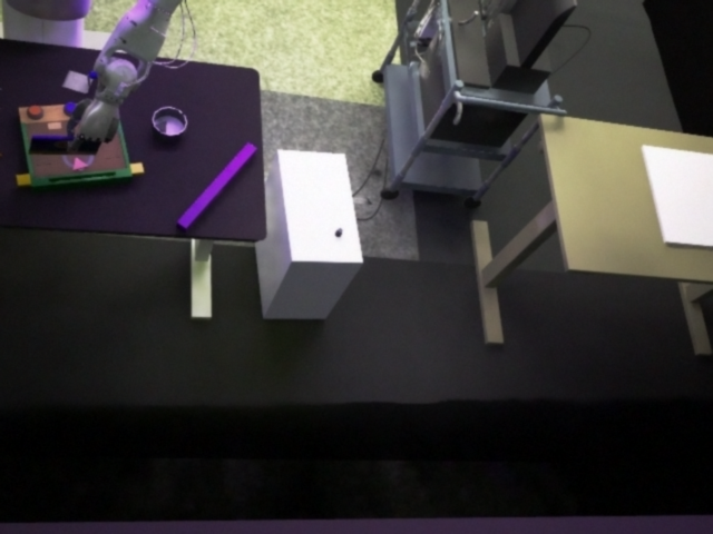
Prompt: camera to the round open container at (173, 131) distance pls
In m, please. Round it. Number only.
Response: 2.4

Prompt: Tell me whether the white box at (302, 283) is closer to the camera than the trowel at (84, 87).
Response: No.

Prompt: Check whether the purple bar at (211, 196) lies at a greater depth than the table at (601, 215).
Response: No.

